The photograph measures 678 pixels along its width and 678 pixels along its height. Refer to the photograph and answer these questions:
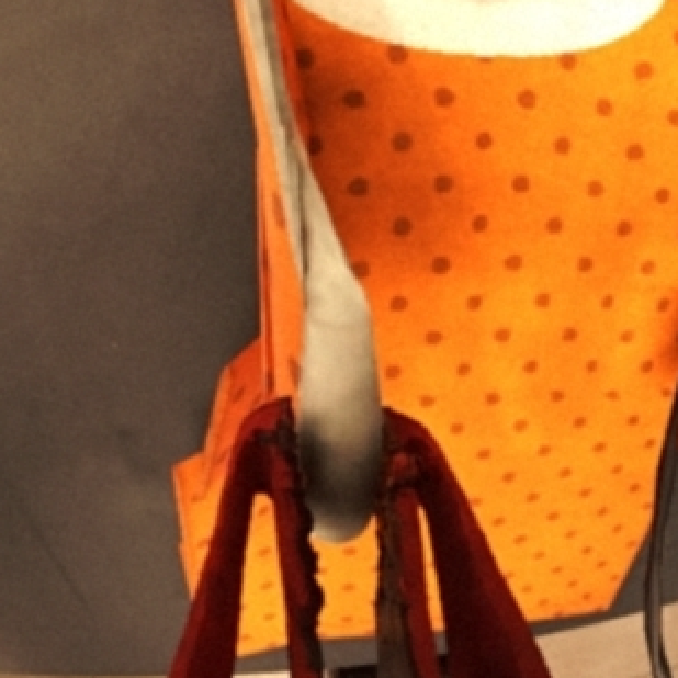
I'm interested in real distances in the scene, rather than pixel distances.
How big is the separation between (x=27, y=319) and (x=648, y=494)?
0.38m

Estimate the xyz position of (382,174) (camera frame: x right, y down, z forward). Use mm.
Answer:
(19, -66, 235)

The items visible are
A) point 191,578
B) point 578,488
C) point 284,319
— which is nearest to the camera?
point 284,319

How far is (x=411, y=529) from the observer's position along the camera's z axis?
2.71 inches

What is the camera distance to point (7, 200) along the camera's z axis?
232 mm

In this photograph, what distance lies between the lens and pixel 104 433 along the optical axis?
0.967 feet

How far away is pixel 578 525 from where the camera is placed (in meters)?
0.35

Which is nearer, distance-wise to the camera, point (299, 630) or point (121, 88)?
point (299, 630)

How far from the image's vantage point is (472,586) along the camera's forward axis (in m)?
0.06

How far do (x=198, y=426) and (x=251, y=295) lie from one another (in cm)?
7.9

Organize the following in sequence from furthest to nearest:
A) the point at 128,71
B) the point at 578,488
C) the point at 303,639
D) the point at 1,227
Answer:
the point at 578,488 > the point at 1,227 > the point at 128,71 > the point at 303,639

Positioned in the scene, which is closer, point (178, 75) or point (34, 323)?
point (178, 75)

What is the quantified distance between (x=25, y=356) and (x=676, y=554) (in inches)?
17.97

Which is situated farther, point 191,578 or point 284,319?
point 191,578

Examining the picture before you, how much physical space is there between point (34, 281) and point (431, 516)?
0.23 meters

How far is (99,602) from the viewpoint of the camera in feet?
1.19

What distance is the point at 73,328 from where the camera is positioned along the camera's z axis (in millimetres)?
265

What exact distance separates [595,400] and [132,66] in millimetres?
274

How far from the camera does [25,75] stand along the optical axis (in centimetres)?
20.8

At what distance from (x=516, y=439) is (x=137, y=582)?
25.6 centimetres

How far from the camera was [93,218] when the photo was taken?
0.24 m

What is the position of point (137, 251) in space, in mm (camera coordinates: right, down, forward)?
(-87, -40, 250)

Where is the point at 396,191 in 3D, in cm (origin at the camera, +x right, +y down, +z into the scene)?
(2.4, -6.0, 24.0)
